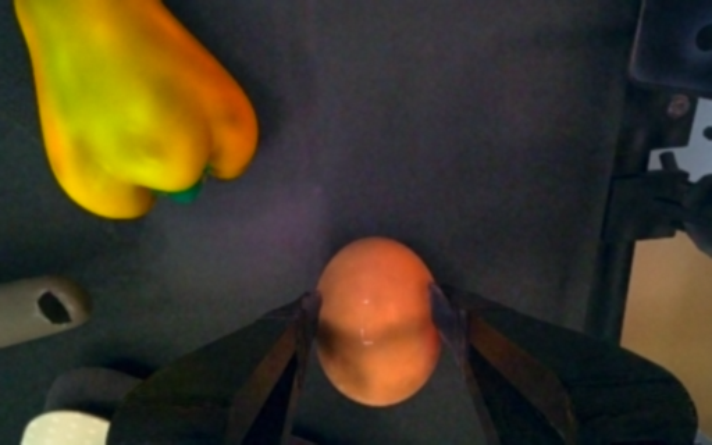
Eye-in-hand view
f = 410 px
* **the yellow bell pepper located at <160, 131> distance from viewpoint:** 8.6 cm.
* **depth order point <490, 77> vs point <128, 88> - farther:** Point <490, 77>.
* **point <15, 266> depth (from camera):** 15.7 cm.
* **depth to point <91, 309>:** 12.9 cm.
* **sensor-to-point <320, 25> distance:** 12.3 cm.
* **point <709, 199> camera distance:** 12.4 cm.
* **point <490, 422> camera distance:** 10.6 cm.
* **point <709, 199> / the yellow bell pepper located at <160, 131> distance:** 15.3 cm.
